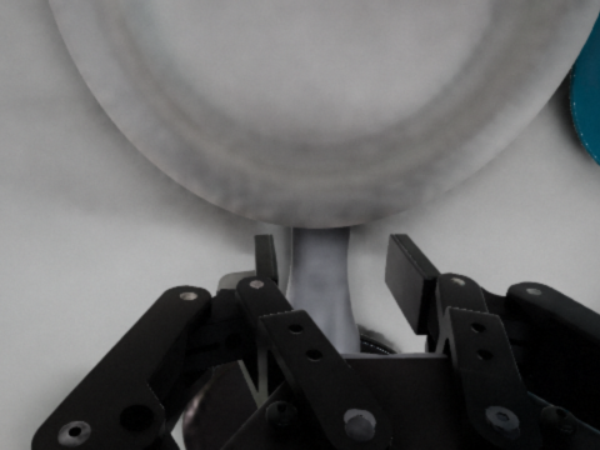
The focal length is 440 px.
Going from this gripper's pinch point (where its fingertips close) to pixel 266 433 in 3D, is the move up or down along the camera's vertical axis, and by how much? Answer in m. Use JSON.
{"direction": "down", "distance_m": 0.028}

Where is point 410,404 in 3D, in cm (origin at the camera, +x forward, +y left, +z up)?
(8.9, -2.2, -3.6)

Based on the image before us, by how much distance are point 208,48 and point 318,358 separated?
115 mm

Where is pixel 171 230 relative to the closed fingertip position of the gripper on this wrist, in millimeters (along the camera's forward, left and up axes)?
(2, 65, 8)

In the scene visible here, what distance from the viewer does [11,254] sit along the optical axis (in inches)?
6.84

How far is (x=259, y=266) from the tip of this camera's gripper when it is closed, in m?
0.043

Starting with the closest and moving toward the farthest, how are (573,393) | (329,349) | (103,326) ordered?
(329,349) → (573,393) → (103,326)

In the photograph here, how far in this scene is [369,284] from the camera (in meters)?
0.197

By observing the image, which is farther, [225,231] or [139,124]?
[225,231]

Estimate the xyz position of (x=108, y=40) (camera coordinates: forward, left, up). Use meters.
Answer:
(0.134, 0.060, 0.058)

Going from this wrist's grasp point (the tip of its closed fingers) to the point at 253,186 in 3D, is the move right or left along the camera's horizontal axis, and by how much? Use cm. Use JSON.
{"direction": "left", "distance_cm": 2.9}

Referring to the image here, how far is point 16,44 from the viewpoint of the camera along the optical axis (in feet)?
0.482

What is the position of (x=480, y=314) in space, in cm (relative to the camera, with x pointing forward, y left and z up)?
(10.9, -4.3, -2.2)

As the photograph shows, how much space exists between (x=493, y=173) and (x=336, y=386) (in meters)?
0.134

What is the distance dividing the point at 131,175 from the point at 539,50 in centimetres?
15.1

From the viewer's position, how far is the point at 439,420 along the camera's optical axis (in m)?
0.085

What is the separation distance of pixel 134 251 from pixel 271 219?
2.50 inches

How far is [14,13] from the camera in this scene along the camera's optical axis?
0.144 m

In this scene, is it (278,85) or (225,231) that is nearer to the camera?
(278,85)

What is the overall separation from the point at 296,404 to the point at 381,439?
0.065 ft

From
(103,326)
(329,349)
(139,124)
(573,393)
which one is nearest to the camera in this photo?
(329,349)

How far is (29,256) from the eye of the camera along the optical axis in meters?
0.175

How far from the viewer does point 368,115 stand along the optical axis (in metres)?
0.168

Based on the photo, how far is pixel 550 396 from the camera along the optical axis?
0.120 meters

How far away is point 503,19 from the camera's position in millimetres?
159

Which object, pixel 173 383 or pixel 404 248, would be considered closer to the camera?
pixel 173 383

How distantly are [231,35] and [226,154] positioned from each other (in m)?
0.041
